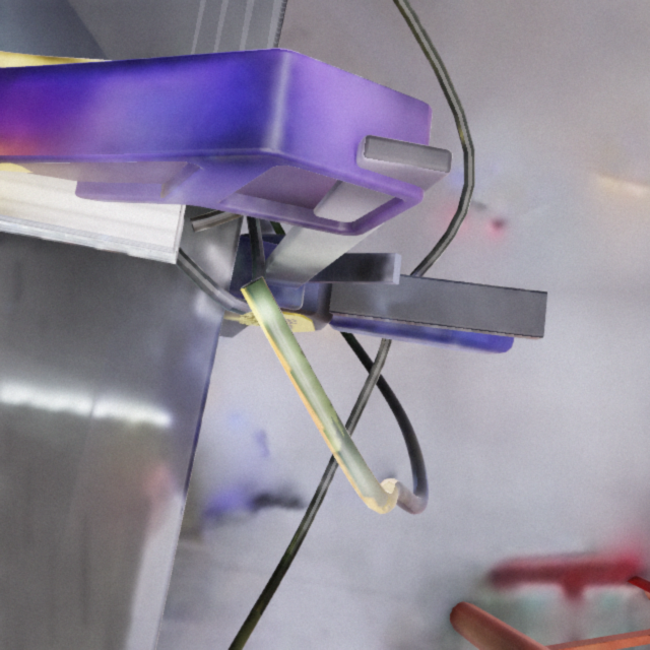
depth at point [596, 602]	108.3 cm.
point [587, 412] depth estimate	112.1 cm.
estimated depth of point [642, 14]	123.4 cm.
